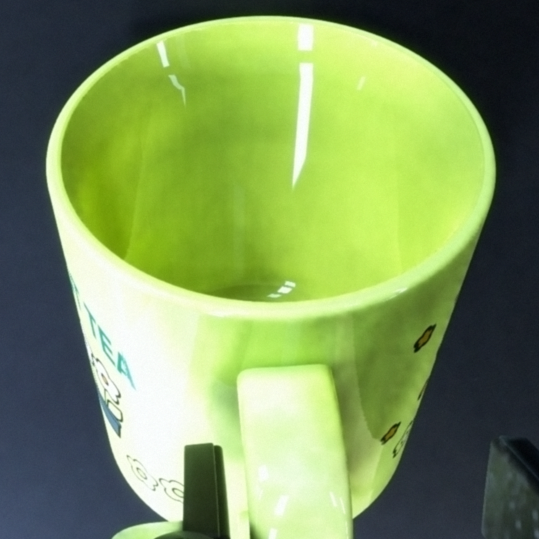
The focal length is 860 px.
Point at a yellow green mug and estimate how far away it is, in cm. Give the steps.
Position in the image: (220, 183)
Edges: (150, 507), (323, 21)
Apparent size = √((323 − 150)² + (507 − 21)²) = 516 px
Actual size ≈ 12.0 cm
Distance from the camera = focal length × actual size / apparent size = 860 × 12.0 / 516 = 20.0 cm
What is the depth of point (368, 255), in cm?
22.5
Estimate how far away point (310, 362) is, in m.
0.152
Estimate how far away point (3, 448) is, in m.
0.332
